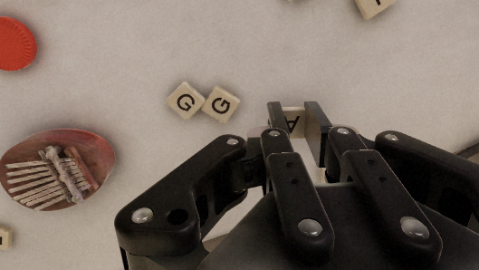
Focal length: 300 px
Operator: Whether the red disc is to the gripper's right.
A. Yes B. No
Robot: B.
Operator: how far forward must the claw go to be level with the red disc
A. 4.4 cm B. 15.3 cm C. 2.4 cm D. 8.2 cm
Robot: C.
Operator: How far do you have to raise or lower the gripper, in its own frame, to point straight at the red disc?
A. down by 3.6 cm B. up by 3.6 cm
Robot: B.
